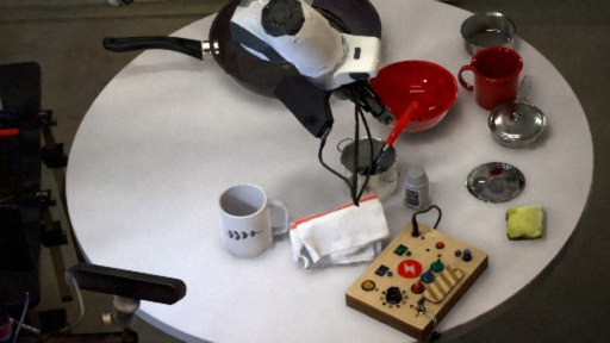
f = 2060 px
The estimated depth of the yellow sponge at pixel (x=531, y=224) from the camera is 3.38 meters.
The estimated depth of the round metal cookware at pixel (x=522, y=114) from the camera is 3.55 meters.
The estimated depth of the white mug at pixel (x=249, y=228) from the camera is 3.35 meters.
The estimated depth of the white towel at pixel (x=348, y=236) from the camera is 3.34 meters.
